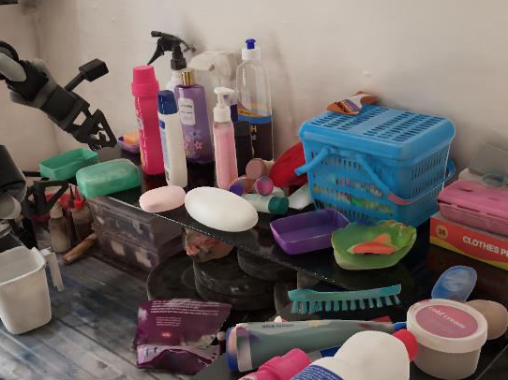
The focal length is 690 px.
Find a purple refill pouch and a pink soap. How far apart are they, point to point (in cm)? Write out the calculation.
Purple refill pouch: at (193, 314), depth ~ 129.3 cm
Pink soap: at (168, 197), depth ~ 119.2 cm
Difference across the image ~ 22.3 cm
Depth difference = 129.3 - 119.2 = 10.1 cm
Total distance = sqrt(difference across the image**2 + depth difference**2) = sqrt(22.3**2 + 10.1**2) = 24.5 cm
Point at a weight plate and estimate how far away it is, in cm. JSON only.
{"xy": [237, 301], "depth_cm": 129.8}
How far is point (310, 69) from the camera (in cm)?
122.4
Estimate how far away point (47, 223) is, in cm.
176.1
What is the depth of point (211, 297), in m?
1.32
